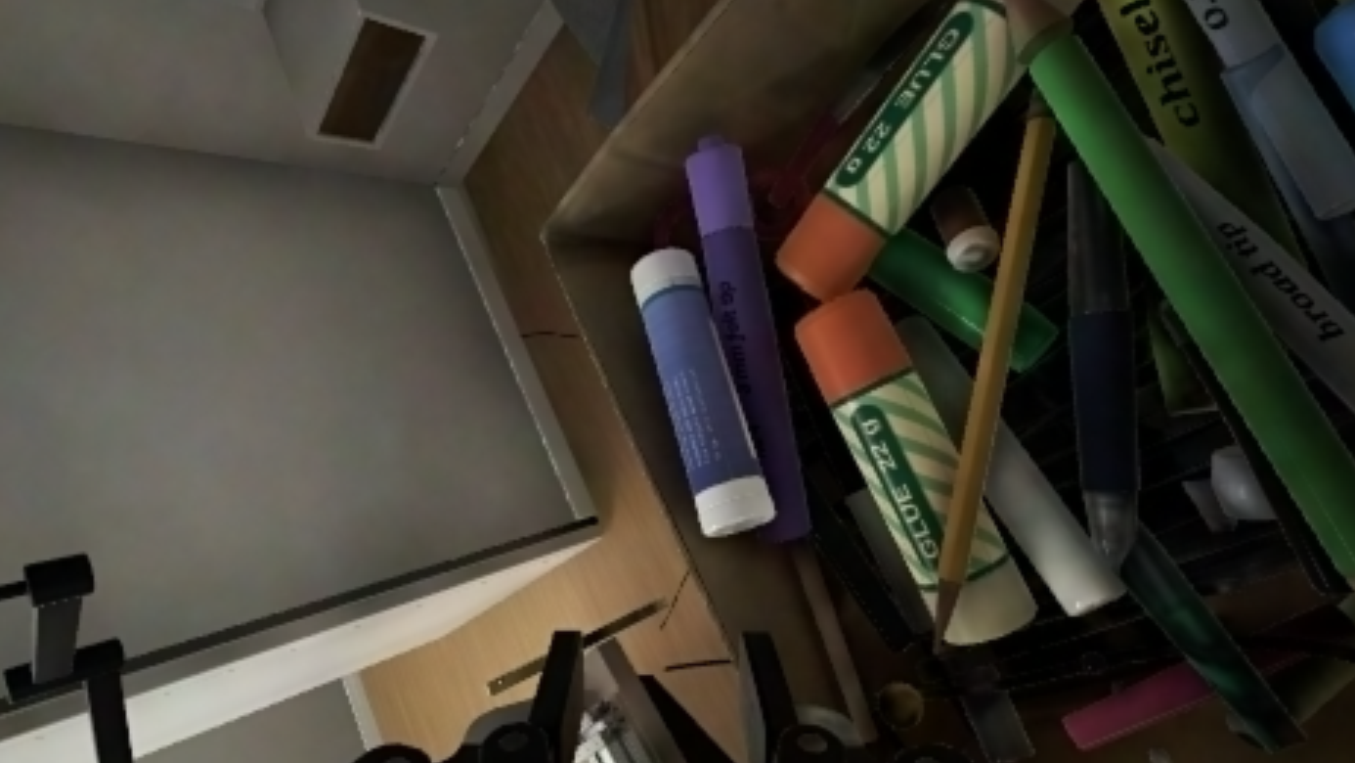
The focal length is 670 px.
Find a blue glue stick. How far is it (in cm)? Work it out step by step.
Location: (699, 415)
Endpoints: (652, 252), (742, 530)
Size in pixels = sqrt((742 - 652)^2 + (530 - 252)^2) = 292 px
True size ≈ 9.4 cm
Depth = focal length * true size / size in pixels = 670 * 9.4 / 292 = 21.6 cm
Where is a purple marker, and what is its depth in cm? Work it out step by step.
Location: (761, 362)
Endpoints: (708, 135), (785, 539)
Size in pixels = sqrt((785 - 708)^2 + (539 - 135)^2) = 411 px
True size ≈ 12.7 cm
Depth = focal length * true size / size in pixels = 670 * 12.7 / 411 = 20.7 cm
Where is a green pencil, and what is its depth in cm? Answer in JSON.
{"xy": [1098, 112], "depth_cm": 15.4}
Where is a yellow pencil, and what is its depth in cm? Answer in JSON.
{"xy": [1010, 294], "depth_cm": 17.5}
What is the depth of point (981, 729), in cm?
19.0
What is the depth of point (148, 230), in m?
1.416
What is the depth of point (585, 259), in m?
0.238
